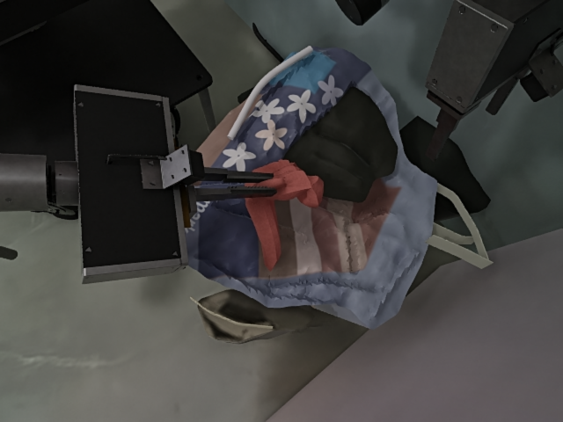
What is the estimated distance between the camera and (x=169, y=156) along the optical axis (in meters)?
0.303

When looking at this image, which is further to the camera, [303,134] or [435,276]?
[435,276]

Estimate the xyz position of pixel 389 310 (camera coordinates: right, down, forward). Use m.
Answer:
(0.161, 0.149, 0.529)

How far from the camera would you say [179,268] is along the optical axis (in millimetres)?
304

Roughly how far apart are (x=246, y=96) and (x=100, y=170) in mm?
634

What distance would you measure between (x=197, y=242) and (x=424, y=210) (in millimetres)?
362

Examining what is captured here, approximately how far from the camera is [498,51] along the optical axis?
23.7 cm

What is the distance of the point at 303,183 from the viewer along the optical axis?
1.283 feet

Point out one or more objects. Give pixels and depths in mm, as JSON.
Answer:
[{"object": "red cloth", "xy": [286, 178], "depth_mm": 385}]

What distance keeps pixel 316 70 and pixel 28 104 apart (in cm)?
47.0

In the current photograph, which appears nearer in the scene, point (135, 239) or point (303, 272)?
point (135, 239)

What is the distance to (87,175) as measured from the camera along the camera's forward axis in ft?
0.909

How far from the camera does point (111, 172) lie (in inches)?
11.29

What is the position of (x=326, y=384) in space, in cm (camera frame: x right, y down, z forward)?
(8.3, 32.0, 65.3)

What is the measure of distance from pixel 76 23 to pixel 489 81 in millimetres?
680

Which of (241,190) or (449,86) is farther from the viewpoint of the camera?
(241,190)

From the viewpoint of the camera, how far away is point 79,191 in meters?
0.271

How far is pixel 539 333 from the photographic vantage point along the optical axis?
315mm
